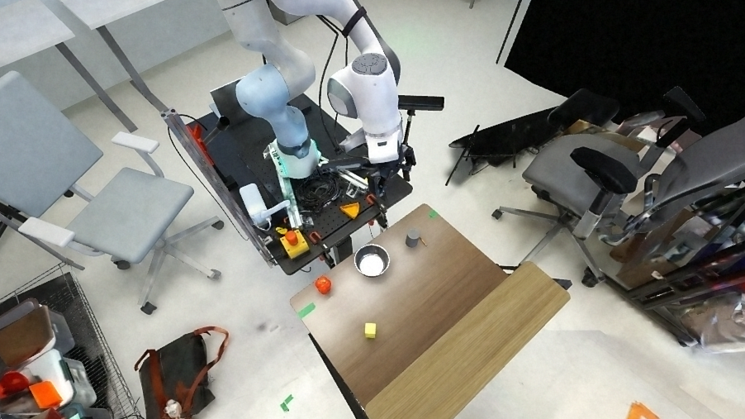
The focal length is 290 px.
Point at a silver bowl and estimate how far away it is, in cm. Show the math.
Location: (364, 262)
Endpoints: (360, 271), (384, 247)
Apparent size = √((384 − 360)² + (271 − 247)²) = 34 px
Real size ≈ 11.7 cm
Distance from the camera = focal length × real size / apparent size = 290 × 11.7 / 34 = 99.8 cm
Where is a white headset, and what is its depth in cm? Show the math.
Location: (260, 208)
Endpoints: (241, 187), (274, 214)
Apparent size = √((274 − 241)² + (214 − 187)²) = 43 px
Real size ≈ 15.7 cm
Distance from the camera = focal length × real size / apparent size = 290 × 15.7 / 43 = 105.9 cm
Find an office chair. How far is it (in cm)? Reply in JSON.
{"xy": [606, 175], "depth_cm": 106.3}
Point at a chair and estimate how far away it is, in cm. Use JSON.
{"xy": [1, 148], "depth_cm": 115.9}
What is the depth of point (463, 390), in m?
0.70
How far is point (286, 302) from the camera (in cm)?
169.3
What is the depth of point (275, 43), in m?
0.76
